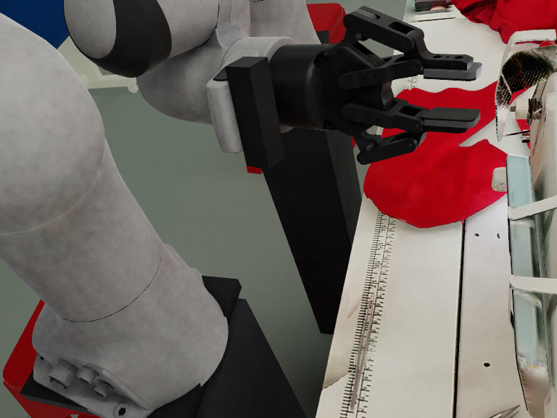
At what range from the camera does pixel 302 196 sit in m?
1.021

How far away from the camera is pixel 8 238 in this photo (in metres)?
0.313

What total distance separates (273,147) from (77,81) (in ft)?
0.689

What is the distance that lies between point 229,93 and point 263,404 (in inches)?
16.04

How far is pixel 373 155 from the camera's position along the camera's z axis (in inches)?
18.25

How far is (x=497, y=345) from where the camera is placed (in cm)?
48.8

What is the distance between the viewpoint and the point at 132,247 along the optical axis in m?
0.410

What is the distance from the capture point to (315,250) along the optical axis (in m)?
1.148

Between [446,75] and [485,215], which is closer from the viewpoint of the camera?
[446,75]

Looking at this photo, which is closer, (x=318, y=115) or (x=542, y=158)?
(x=542, y=158)

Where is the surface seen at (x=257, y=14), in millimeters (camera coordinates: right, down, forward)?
(-31, -283, 761)

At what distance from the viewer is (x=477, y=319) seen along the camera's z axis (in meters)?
0.509

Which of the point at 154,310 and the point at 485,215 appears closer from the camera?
the point at 154,310

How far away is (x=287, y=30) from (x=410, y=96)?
208 mm

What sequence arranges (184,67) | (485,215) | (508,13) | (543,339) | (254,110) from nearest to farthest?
(543,339), (254,110), (184,67), (485,215), (508,13)

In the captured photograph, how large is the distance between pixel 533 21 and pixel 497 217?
34.9 cm

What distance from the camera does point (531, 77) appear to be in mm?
405

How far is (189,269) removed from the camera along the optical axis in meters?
0.560

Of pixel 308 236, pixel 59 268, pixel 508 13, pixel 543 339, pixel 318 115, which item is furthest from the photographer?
pixel 308 236

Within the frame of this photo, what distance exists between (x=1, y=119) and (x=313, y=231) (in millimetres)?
891

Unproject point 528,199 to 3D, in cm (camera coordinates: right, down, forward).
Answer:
(16.0, -0.6, 34.2)

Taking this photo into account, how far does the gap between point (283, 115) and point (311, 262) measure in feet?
2.465

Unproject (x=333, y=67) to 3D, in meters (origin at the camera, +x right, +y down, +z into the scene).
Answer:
(0.046, -0.118, 0.441)
